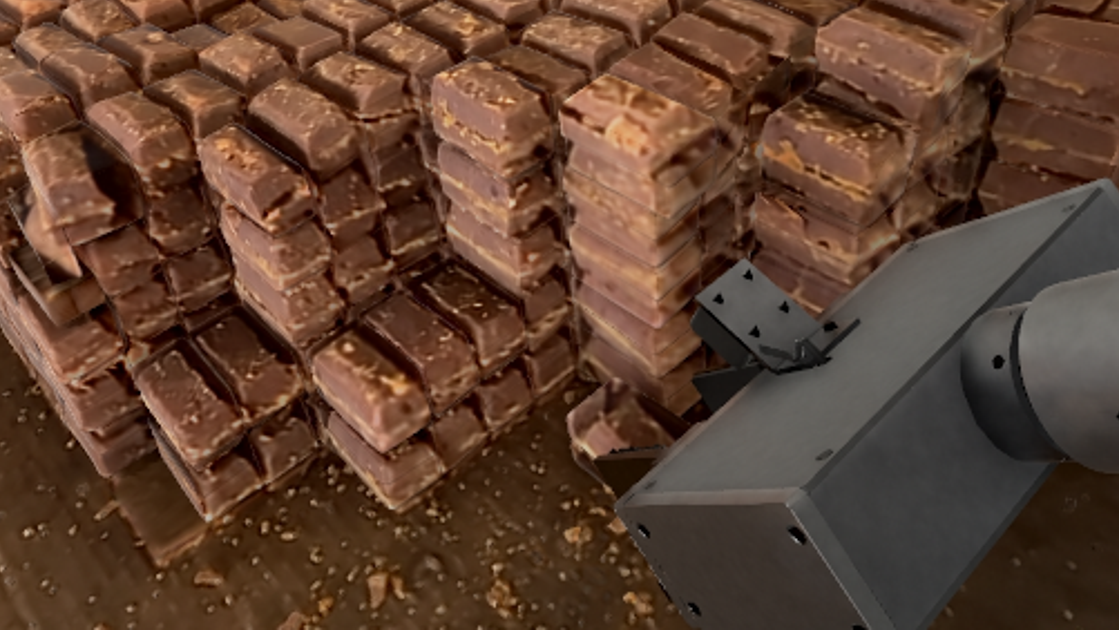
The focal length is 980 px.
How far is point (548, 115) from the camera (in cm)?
42.5
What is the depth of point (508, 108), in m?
0.412
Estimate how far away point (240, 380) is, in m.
0.436
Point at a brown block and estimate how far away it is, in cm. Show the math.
Location: (425, 349)
Edges: (386, 295), (464, 395)
Span in pixels = √((464 - 386)² + (395 - 295)²) = 127 px
True span ≈ 6.1 cm
Depth = focal length × true span / span in pixels = 980 × 6.1 / 127 = 47.1 cm
